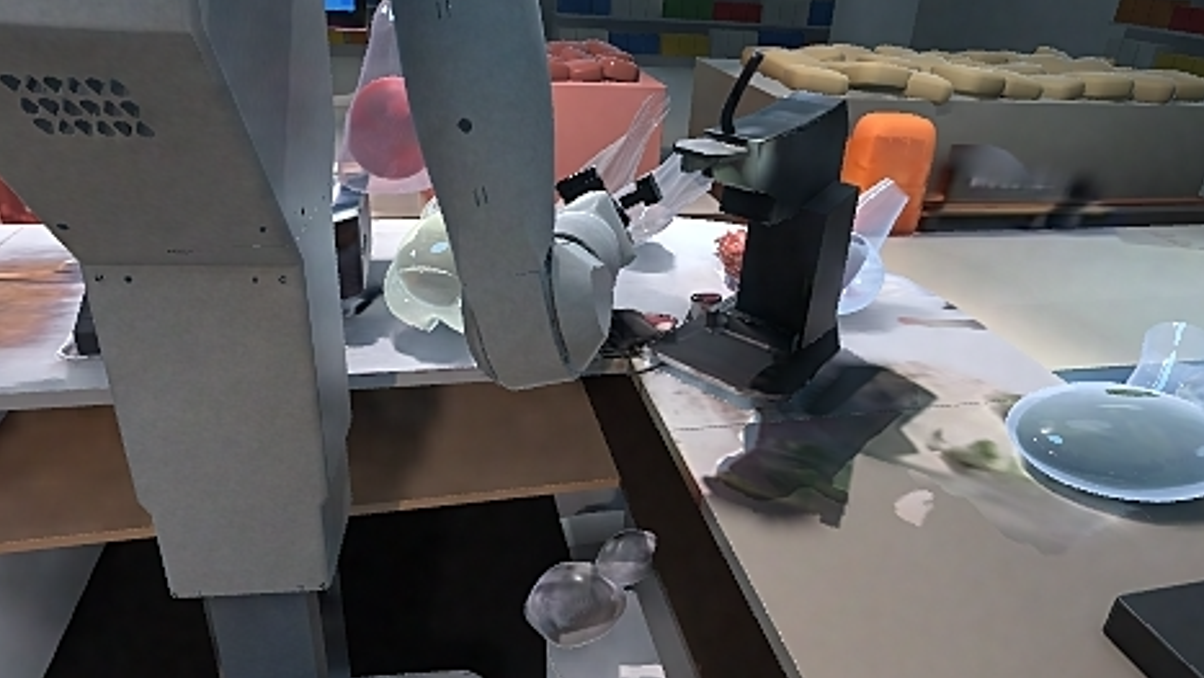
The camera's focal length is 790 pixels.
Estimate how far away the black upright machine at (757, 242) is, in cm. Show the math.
Physical size ≈ 40.5 cm
Opposite edges: (734, 394), (780, 101)
Size in pixels = sqrt((780 - 734)^2 + (394 - 101)^2) = 297 px
Distance from the camera = focal length * physical size / size in pixels = 790 * 40.5 / 297 = 107.7 cm
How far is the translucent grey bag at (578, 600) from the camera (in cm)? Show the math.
Physical size ≈ 19.0 cm
Opposite edges: (531, 625), (652, 563)
Size in pixels = sqrt((652 - 531)^2 + (625 - 563)^2) = 136 px
Distance from the camera = focal length * physical size / size in pixels = 790 * 19.0 / 136 = 110.4 cm
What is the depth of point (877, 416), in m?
1.08
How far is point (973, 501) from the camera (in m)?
0.92
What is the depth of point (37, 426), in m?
1.32
